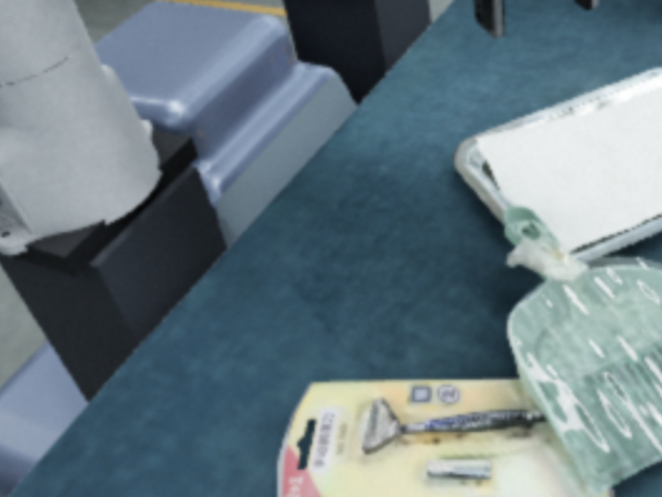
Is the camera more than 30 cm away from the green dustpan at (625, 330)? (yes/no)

Yes

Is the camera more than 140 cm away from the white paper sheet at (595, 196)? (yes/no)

No

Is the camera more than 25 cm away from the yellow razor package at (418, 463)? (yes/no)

Yes

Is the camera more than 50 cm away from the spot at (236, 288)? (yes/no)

Yes

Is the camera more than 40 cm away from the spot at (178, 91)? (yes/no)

Yes

